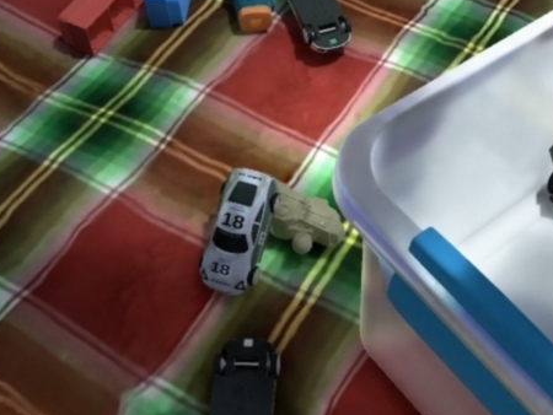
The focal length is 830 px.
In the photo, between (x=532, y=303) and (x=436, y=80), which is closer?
(x=436, y=80)

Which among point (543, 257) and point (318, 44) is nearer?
point (543, 257)

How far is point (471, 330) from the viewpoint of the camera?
247 mm

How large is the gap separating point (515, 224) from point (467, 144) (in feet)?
0.309

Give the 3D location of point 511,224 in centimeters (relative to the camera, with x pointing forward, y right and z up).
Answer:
(41.8, 12.0, -0.9)

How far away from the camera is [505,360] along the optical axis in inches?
9.48

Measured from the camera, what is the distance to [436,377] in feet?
1.054

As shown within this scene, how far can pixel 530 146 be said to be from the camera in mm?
384

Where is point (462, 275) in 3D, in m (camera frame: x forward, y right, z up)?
(0.248, 0.056, -0.021)

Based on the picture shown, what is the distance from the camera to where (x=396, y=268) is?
0.267 meters

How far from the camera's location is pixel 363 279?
33.9 cm

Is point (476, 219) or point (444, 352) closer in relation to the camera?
point (444, 352)

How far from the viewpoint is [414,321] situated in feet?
0.888

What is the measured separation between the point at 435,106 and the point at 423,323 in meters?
0.085

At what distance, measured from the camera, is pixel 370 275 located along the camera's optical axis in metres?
0.323

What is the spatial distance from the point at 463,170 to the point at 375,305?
2.84 inches

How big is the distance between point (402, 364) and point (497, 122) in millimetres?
109
